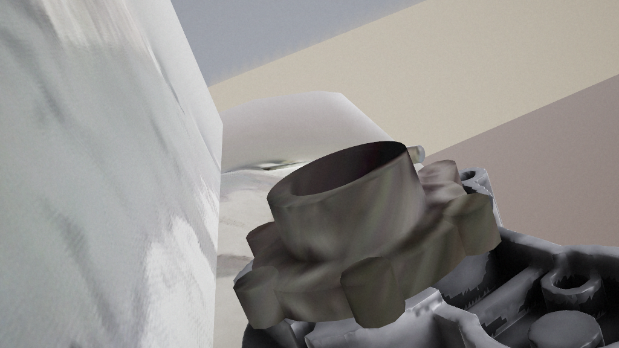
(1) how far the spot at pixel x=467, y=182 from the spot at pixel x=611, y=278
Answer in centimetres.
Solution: Approximately 7.1 cm.
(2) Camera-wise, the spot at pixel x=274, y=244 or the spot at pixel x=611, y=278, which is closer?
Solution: The spot at pixel x=611, y=278.
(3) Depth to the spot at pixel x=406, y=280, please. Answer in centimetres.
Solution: Approximately 15.0 cm.
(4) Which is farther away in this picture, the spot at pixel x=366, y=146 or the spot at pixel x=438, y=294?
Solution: The spot at pixel x=366, y=146.
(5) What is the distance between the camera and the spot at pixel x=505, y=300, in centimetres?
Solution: Approximately 15.4 cm.
